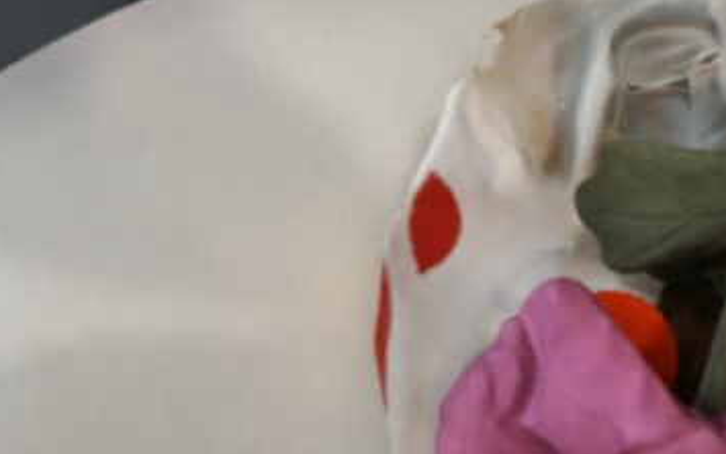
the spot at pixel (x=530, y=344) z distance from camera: 9.2 in
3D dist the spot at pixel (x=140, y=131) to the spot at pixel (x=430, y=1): 6.0 in
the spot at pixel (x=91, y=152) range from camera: 11.2 in
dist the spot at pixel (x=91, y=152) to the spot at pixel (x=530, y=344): 8.3 in
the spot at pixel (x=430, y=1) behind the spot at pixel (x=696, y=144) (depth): 3.1 in
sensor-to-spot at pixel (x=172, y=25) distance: 11.6 in
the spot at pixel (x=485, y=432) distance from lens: 8.8 in
